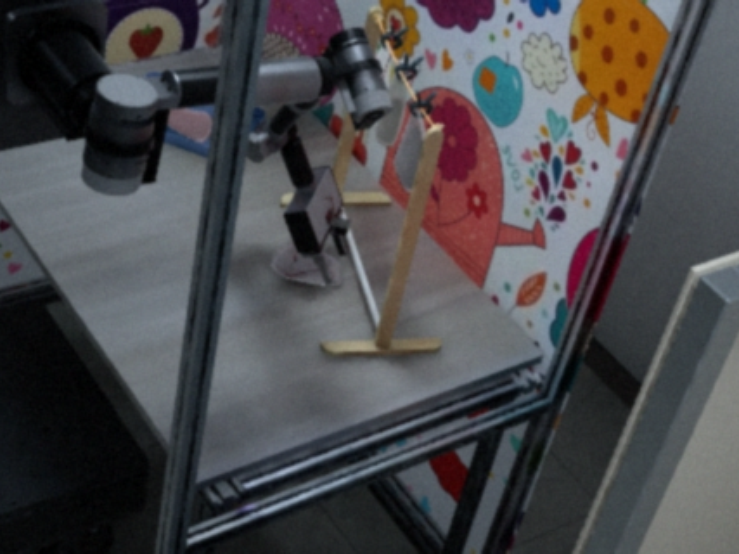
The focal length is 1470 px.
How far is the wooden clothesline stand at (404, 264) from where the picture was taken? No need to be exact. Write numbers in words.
two hundred forty-six centimetres
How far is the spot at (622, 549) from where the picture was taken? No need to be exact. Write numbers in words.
one hundred thirty-two centimetres
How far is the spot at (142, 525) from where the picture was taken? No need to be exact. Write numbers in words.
three hundred fifteen centimetres
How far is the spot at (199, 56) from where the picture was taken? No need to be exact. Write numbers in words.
three hundred twenty centimetres
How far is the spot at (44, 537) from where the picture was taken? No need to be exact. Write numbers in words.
two hundred seventy-four centimetres
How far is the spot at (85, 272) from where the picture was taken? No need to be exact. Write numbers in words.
two hundred sixty centimetres
